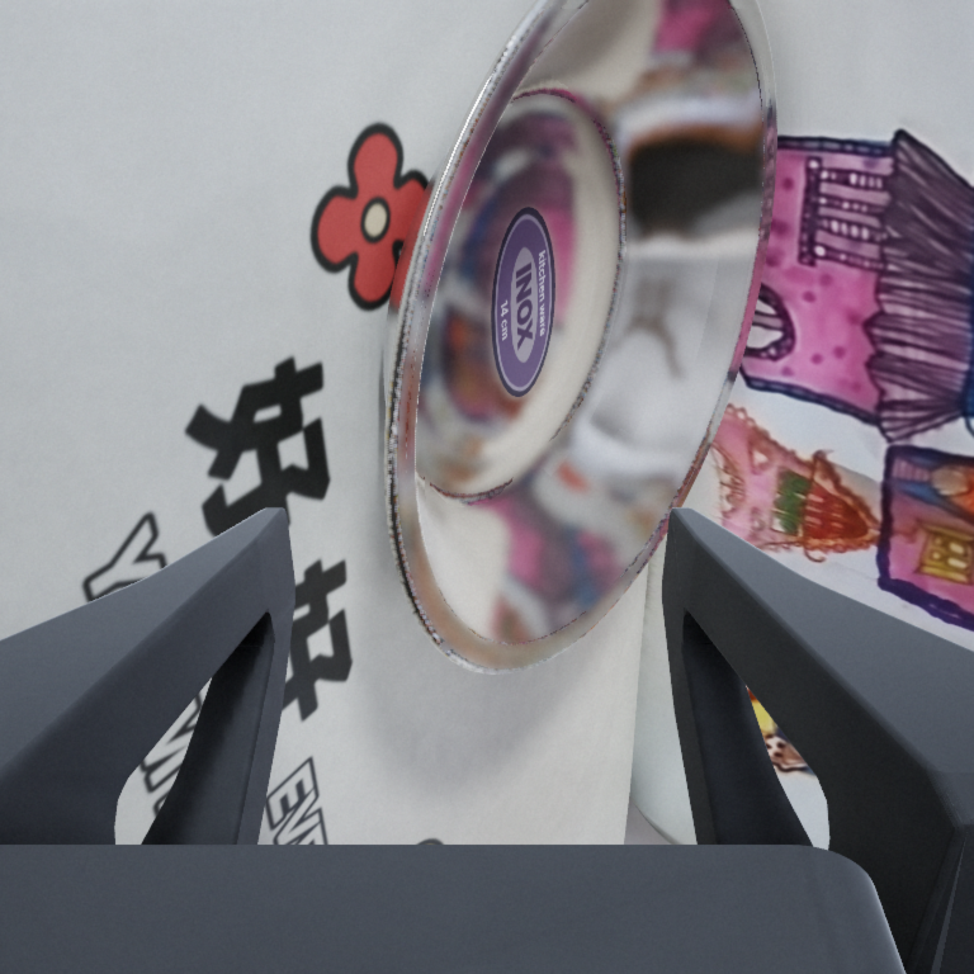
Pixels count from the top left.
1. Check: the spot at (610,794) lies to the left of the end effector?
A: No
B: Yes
A
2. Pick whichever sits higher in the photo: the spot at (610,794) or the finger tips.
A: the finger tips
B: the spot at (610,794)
A
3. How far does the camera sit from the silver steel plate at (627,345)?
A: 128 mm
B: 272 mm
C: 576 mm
B
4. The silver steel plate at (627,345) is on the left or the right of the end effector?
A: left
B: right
B
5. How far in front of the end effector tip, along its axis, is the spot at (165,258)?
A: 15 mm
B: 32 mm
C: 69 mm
B
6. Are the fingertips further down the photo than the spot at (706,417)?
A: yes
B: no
A
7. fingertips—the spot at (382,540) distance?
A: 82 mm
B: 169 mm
A
